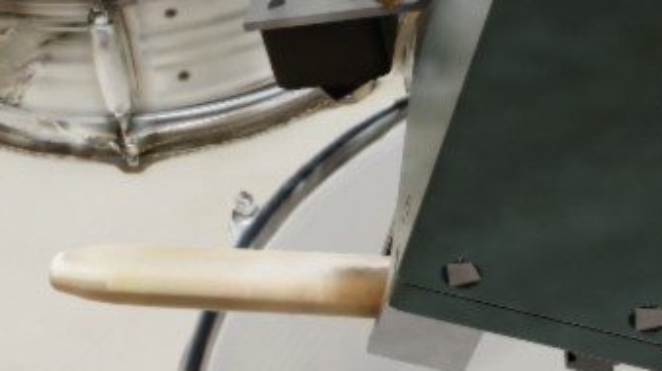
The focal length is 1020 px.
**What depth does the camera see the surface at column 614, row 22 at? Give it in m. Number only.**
0.113

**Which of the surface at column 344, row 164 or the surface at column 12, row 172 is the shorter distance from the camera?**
surface at column 344, row 164

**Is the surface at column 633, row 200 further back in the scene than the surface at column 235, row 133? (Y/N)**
N

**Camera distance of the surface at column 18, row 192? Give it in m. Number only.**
0.606

